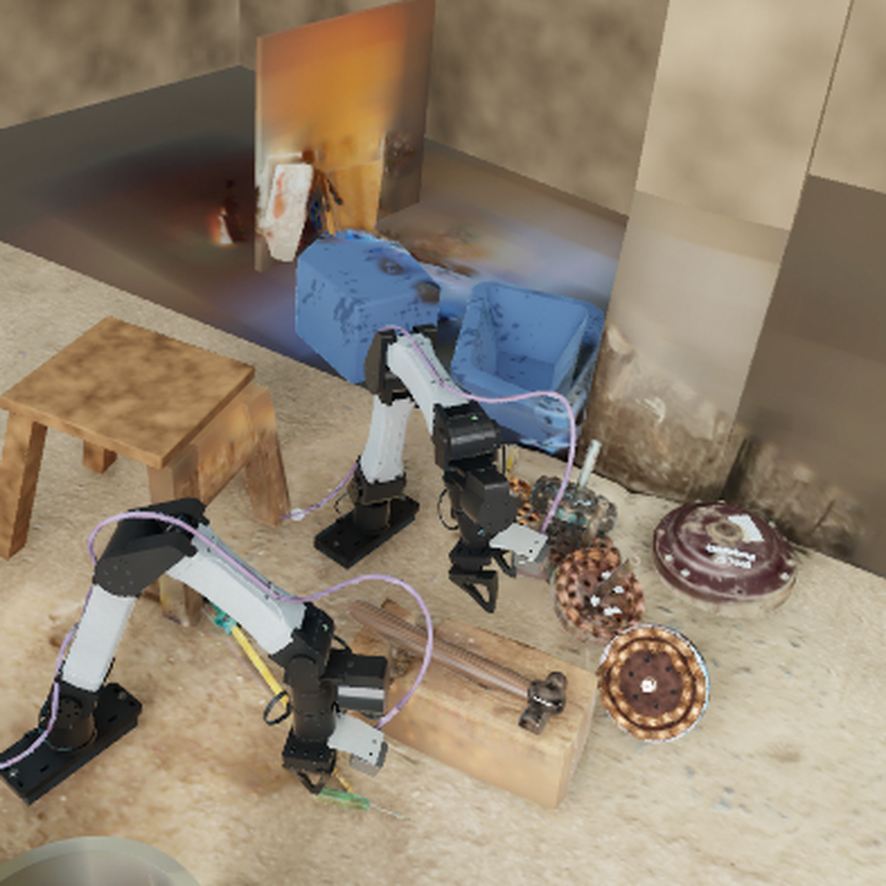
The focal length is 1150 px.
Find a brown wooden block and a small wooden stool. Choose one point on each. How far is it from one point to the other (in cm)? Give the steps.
Brown wooden block: at (458, 713), depth ≈ 160.2 cm
Small wooden stool: at (176, 431), depth ≈ 174.9 cm
Offset in the image plane ≈ 56.7 cm
Depth offset = 174.9 − 160.2 = 14.7 cm
Distance = √(offset in the image plane² + depth offset²) = √(56.7² + 14.7²) = 58.6 cm
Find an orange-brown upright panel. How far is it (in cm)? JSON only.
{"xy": [309, 170], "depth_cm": 255.7}
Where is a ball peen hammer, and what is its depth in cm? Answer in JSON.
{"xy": [474, 666], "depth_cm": 164.3}
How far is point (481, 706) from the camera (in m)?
1.602
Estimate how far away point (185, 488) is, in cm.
174.5
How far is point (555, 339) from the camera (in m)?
2.590
